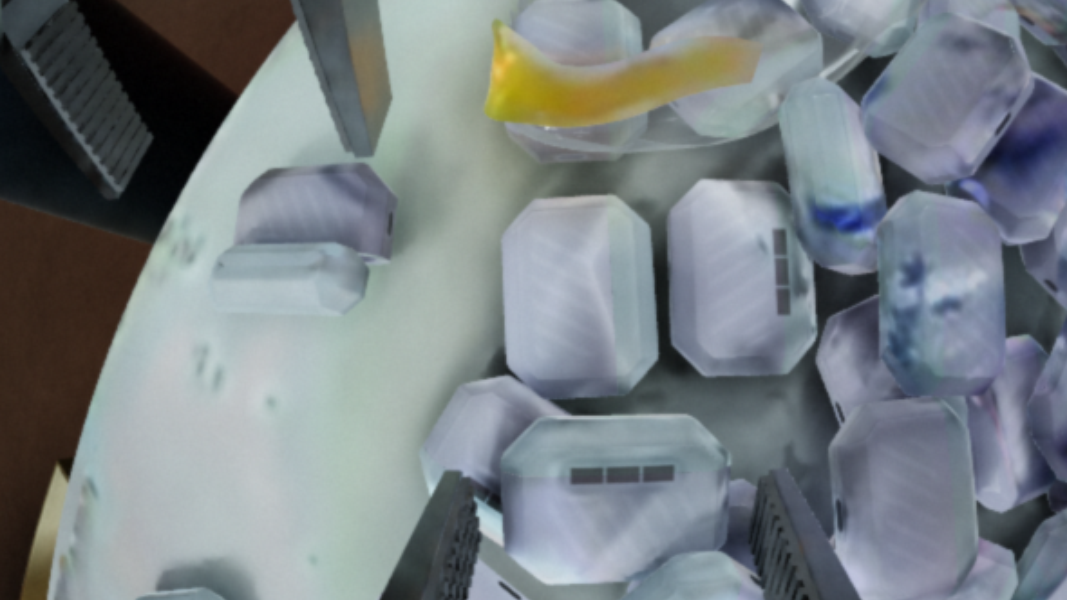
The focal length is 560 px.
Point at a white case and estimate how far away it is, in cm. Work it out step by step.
Location: (603, 488)
Edges: (501, 500), (728, 496)
Size in pixels = √((728 - 501)² + (500 - 496)²) = 227 px
True size ≈ 5.7 cm
Distance = focal length × true size / size in pixels = 560 × 5.7 / 227 = 14.1 cm
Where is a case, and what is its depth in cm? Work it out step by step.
Location: (769, 275)
Edges: (738, 180), (744, 375)
Size in pixels = √((744 - 738)² + (375 - 180)²) = 195 px
True size ≈ 5.7 cm
Distance = focal length × true size / size in pixels = 560 × 5.7 / 195 = 16.4 cm
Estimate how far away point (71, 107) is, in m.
0.09
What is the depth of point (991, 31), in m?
0.12
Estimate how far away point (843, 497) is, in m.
0.14
